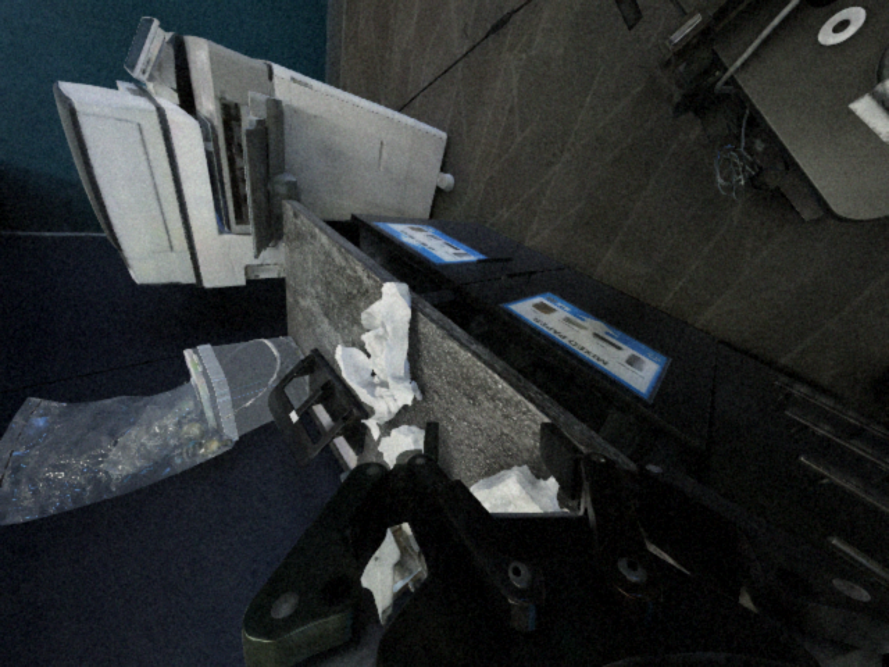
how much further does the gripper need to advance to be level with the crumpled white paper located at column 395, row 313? Something like 25.4 centimetres.
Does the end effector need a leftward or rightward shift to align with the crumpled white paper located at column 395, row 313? From what I can see, left.
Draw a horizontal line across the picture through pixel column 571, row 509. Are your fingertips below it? No.
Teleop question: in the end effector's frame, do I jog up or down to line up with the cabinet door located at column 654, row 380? To aim directly at the cabinet door located at column 654, row 380, the end effector must shift, in its own frame, down.
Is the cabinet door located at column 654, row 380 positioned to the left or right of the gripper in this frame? From what I can see, right.
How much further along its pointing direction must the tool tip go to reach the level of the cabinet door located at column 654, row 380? The cabinet door located at column 654, row 380: 28.8 centimetres.
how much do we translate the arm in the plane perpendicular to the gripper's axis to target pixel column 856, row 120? 27.2 centimetres to the right and 20.8 centimetres up should do it.
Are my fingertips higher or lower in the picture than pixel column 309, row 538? The fingertips are higher in the picture.
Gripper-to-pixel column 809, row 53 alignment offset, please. Correction is 24.8 centimetres to the right and 26.2 centimetres up.
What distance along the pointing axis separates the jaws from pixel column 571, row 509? Still 12.7 centimetres.
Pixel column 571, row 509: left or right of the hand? Pixel column 571, row 509? right.
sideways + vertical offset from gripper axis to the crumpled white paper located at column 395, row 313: To line the gripper up with the crumpled white paper located at column 395, row 313 in its own frame, it should move 8.8 centimetres to the left and 6.4 centimetres up.
